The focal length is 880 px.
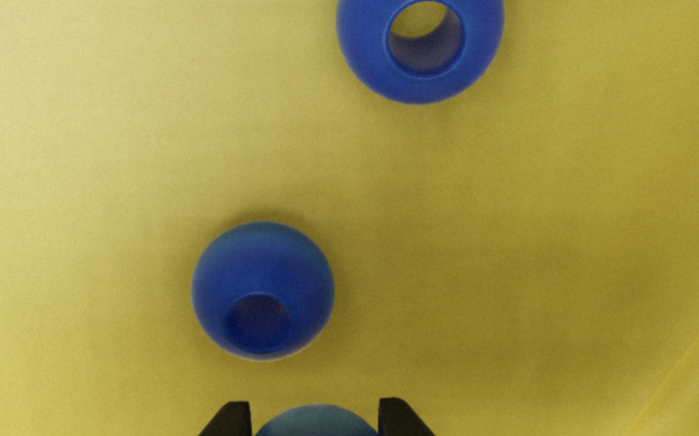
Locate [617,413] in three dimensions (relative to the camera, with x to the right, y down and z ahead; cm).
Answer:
(4.1, 3.0, 13.7)

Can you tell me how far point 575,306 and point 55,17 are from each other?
0.081m

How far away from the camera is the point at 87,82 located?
11.1 cm

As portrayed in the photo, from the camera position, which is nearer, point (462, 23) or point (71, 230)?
point (462, 23)

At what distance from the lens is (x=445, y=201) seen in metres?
0.120

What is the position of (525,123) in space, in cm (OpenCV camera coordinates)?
(2.3, -1.2, 11.5)

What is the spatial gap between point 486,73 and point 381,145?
0.053 feet

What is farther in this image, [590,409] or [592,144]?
[590,409]

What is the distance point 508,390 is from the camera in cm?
13.4

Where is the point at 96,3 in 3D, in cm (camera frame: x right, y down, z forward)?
(-3.1, -2.6, 10.6)

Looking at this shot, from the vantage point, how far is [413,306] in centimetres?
12.7

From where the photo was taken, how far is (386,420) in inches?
3.96

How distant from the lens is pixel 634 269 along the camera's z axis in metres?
0.125

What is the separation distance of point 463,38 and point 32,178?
60 millimetres

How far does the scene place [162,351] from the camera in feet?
0.425

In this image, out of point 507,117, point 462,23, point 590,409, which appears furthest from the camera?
point 590,409

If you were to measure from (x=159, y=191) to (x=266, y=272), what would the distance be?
0.069ft

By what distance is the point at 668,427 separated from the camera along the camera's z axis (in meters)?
0.137

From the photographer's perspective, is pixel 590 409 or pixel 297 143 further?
pixel 590 409

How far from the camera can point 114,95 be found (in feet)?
0.366

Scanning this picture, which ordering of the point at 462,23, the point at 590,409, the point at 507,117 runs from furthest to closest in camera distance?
1. the point at 590,409
2. the point at 507,117
3. the point at 462,23

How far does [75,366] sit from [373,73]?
0.067 metres
